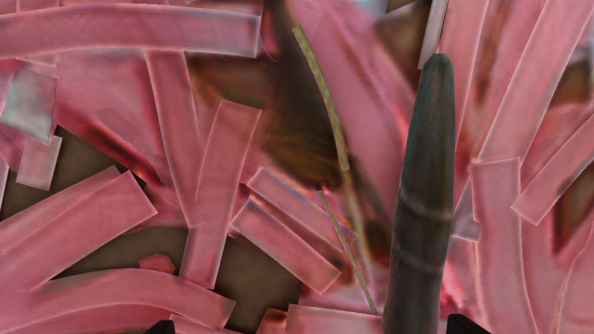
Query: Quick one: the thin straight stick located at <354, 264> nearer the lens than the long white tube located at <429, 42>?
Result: No
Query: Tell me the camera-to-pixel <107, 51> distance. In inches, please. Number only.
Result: 6.3
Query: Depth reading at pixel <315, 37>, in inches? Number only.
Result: 6.2
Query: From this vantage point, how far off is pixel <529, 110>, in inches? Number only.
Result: 6.3
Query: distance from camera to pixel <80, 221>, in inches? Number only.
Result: 6.8
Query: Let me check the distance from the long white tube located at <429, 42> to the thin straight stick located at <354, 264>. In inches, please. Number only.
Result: 3.2
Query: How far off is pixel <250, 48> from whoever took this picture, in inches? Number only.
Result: 6.1
